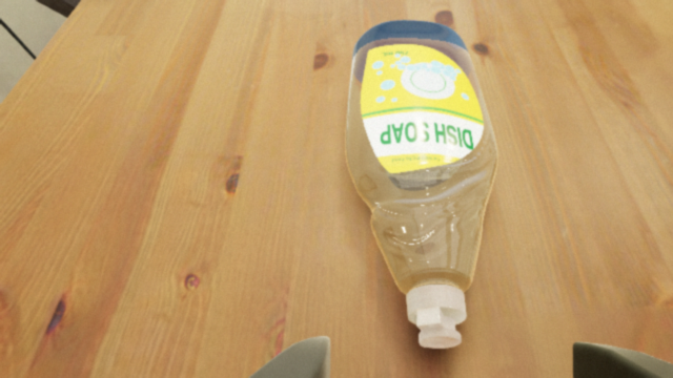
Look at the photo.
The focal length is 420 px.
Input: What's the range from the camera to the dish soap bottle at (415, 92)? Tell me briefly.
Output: Depth: 28.5 cm.
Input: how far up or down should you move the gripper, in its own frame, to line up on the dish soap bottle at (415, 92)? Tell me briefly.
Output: Looks like 11.8 cm up.
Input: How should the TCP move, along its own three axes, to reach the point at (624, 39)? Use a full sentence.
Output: Move the gripper 22.4 cm right, 19.4 cm up and 27.6 cm forward.
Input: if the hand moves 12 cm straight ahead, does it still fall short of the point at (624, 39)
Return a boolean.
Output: True
